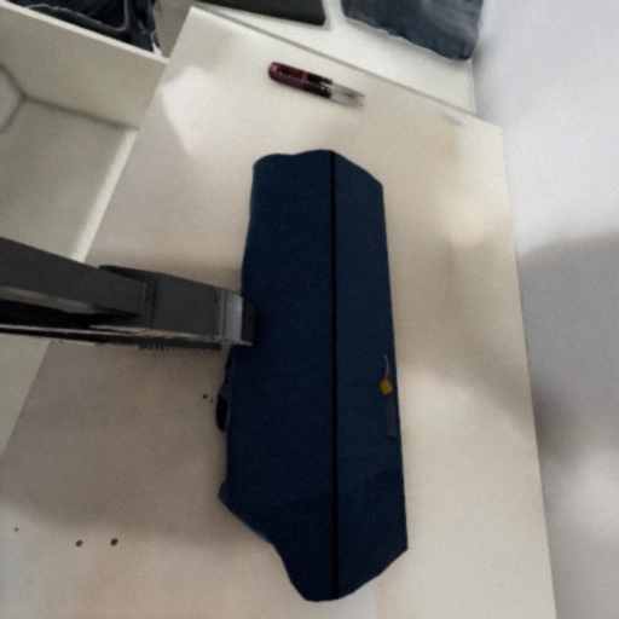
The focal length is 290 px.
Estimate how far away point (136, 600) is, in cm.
18.0
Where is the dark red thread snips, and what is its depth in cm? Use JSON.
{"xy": [305, 76], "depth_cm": 33.4}
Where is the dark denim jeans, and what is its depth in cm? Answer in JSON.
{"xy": [328, 209], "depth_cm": 22.2}
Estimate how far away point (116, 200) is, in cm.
24.7
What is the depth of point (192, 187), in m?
0.268
